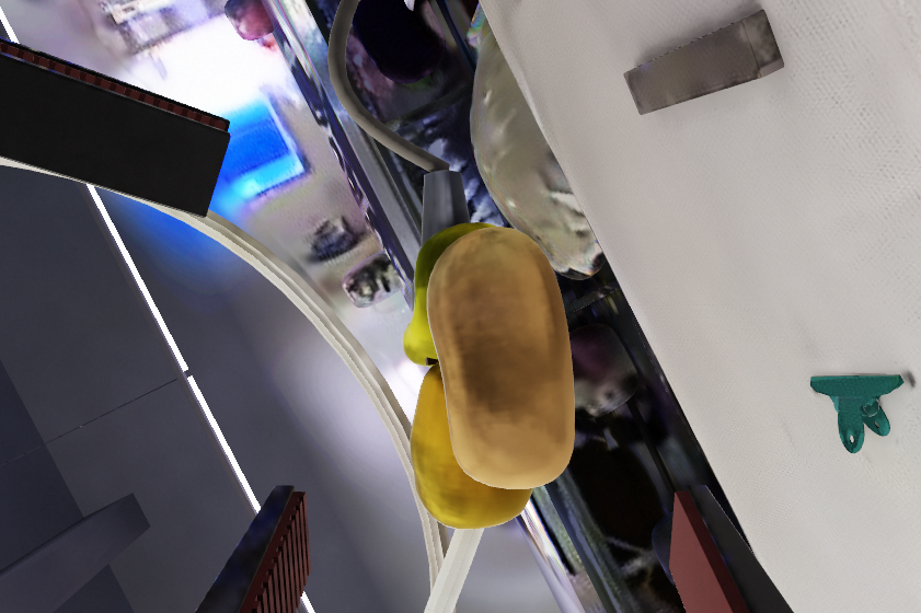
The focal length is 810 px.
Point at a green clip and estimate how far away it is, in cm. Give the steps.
Position in the image: (863, 389)
Edge pixels: (857, 375), (858, 451)
Size in the image = √((858 − 857)² + (451 − 375)²) = 76 px
Actual size ≈ 6.8 cm
Depth = focal length × actual size ÷ size in the image = 810 × 6.8 ÷ 76 = 72.5 cm
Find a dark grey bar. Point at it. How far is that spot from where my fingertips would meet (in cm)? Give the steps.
Where the fingertips would meet: pixel (489, 499), depth ≈ 20.6 cm
Dark grey bar: pixel (722, 49), depth ≈ 65.1 cm
Ahead = object depth − fingertip depth = 65.1 − 20.6 = 44.5 cm
Right of the fingertips ≈ 19.4 cm
Down from the fingertips ≈ -26.2 cm
Distance = √(ahead² + right² + down²) = √(44.5² + 19.4² + (-26.2)²) = 55.2 cm
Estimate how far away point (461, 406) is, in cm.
23.9
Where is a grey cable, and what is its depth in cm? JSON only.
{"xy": [430, 162], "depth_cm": 26.8}
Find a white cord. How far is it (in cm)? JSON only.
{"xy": [462, 559], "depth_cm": 26.6}
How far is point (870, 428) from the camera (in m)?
0.751
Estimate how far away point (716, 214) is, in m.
0.835
